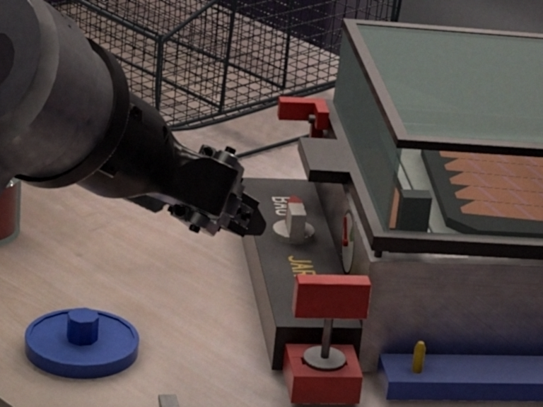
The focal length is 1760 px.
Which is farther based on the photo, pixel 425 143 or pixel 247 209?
pixel 425 143

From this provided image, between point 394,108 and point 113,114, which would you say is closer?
point 113,114

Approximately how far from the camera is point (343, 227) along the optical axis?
1147 mm

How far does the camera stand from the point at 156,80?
4.199ft

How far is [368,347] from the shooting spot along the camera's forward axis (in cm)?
108.4

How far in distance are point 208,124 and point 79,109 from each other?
61.4cm

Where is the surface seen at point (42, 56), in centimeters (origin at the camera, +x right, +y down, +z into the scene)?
(-9.2, -5.9, 70.8)

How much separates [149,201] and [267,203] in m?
0.361

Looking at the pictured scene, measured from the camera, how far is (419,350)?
1.062 metres

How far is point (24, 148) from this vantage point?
71.1 cm

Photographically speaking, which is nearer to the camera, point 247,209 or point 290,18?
point 247,209

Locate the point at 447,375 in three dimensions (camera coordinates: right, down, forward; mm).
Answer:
(107, 105, 1070)

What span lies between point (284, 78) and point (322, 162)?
247 mm

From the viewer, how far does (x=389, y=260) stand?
1.061 metres

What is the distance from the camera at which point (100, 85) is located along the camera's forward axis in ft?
2.441

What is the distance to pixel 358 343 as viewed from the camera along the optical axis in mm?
1082

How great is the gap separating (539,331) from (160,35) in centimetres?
36.1
